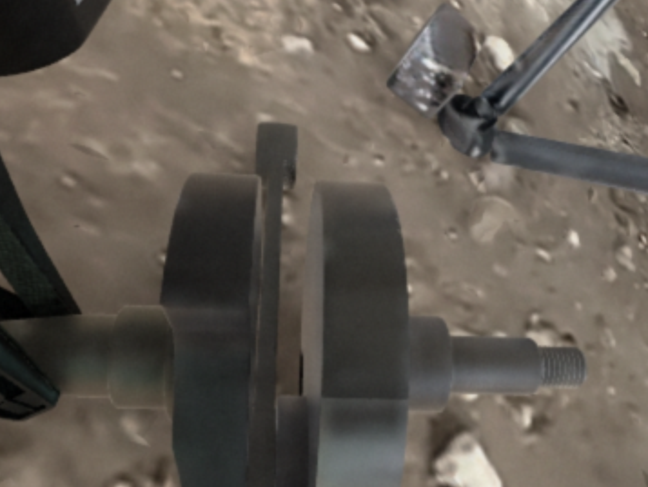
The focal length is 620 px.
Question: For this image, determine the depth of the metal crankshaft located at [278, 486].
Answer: 14.4 cm

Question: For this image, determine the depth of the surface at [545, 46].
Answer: 30.2 cm

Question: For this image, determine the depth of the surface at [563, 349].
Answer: 17.0 cm

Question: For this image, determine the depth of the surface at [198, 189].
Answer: 14.0 cm

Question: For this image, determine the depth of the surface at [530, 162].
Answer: 27.9 cm

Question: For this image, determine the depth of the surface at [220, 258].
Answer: 12.5 cm

